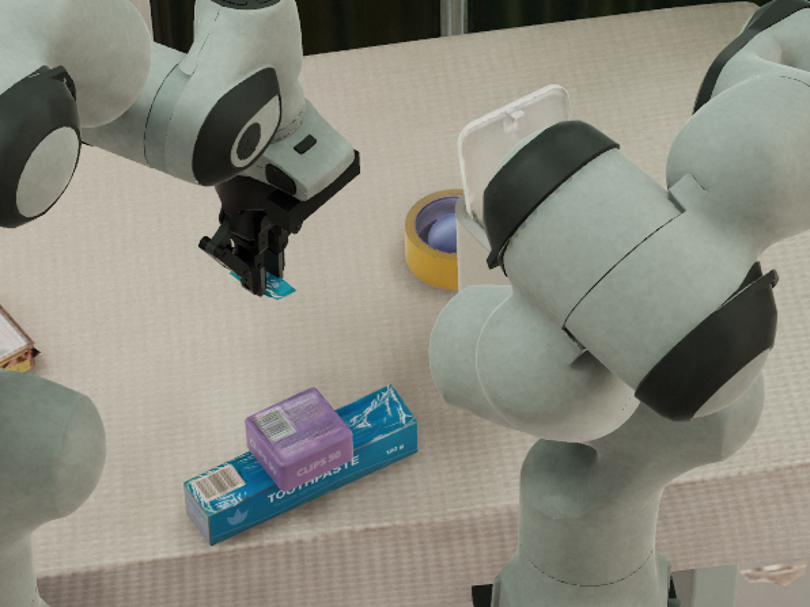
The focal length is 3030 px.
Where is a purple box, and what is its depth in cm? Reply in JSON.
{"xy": [294, 455], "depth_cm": 259.9}
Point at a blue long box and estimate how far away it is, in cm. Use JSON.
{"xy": [242, 484], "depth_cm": 262.5}
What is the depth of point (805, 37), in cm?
226.9
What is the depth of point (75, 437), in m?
2.230
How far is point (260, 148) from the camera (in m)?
2.418
